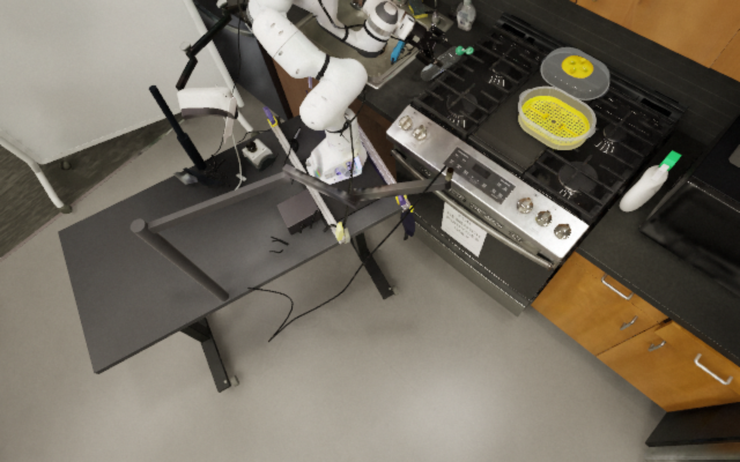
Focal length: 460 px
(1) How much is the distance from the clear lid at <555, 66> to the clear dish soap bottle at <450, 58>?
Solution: Estimated: 0.37m.
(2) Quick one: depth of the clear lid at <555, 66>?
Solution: I'd estimate 1.61m.
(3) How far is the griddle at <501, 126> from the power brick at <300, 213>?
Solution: It comes to 0.76m.
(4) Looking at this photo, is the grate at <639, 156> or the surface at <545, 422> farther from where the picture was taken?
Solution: The surface at <545, 422>, it's more distant.
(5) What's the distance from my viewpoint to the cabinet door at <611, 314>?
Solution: Approximately 1.68m.
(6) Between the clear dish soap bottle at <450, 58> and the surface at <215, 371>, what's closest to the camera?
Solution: Pretty sure it's the clear dish soap bottle at <450, 58>.
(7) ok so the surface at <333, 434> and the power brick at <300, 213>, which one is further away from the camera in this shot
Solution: The more distant is the surface at <333, 434>.
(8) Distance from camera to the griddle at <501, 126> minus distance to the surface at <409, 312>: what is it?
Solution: Around -0.72m, I think.
